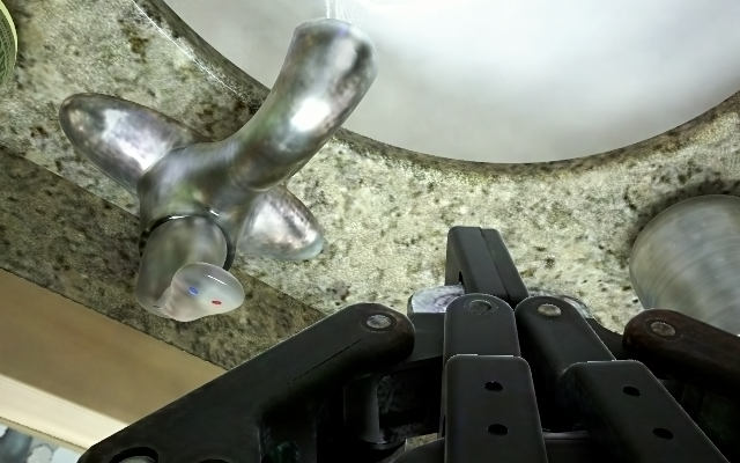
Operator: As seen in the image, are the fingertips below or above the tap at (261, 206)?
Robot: below
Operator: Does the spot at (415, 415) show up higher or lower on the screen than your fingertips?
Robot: lower
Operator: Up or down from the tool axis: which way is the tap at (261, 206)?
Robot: down
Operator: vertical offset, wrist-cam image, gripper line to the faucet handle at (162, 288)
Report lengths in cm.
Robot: 7.7 cm down
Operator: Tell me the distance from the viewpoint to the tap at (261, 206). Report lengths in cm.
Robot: roughly 41.3 cm
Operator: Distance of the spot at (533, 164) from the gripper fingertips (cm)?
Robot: roughly 27.6 cm
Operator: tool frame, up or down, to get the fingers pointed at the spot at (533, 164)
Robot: down
